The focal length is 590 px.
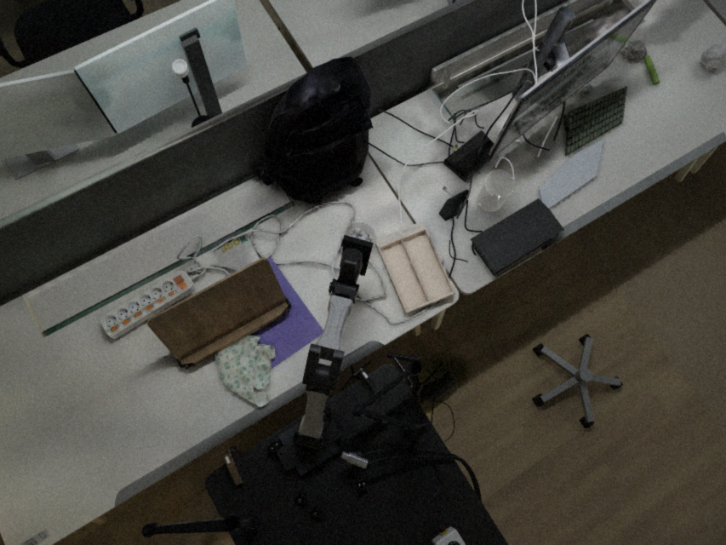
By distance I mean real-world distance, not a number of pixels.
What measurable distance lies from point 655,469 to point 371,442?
1.509m

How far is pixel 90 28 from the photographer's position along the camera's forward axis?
2544mm

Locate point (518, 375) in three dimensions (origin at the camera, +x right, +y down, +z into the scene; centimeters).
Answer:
(71.4, 47.0, 268.7)

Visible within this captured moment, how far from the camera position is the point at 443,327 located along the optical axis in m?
2.733

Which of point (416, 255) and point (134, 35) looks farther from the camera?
point (134, 35)

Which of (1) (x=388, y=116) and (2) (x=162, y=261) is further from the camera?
(1) (x=388, y=116)

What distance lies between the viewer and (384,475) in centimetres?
182.9

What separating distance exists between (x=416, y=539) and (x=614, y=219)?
1.927m

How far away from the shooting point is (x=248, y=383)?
188.1cm

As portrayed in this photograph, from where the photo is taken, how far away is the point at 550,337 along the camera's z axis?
9.009 feet

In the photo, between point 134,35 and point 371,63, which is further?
point 134,35

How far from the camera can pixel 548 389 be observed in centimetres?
267.5

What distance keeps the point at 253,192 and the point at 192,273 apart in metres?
0.359

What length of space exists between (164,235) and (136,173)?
0.352m

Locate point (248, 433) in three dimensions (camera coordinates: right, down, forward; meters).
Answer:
(-0.500, 0.698, 2.552)

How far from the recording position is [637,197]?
9.789 ft

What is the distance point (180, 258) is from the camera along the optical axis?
193.2cm
